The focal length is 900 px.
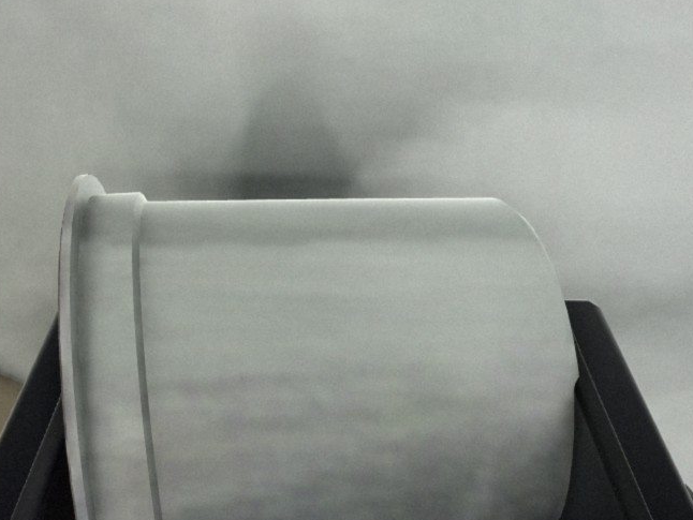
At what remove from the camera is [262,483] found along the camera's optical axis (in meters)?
0.075

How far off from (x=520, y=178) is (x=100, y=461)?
0.106m

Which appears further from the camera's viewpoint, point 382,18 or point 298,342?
point 382,18

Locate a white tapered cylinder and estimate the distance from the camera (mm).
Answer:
(316, 370), 76 mm

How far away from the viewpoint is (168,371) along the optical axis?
2.89 inches

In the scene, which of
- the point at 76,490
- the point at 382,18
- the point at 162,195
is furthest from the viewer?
the point at 162,195

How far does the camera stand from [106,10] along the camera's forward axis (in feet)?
0.449

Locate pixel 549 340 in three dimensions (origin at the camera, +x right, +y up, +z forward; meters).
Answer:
(0.018, -0.007, 0.081)

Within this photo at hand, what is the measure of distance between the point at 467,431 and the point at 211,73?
8.6 cm

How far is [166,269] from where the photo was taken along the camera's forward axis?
0.078 metres

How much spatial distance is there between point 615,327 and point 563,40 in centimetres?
6.7

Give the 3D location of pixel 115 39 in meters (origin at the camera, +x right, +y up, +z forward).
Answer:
(-0.036, 0.035, 0.140)

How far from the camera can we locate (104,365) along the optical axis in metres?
0.072

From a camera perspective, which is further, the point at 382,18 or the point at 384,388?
the point at 382,18

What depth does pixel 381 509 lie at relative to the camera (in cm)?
7.8

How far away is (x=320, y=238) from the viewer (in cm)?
8.3

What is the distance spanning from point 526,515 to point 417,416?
0.66 inches

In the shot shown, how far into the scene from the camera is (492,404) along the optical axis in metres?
0.079
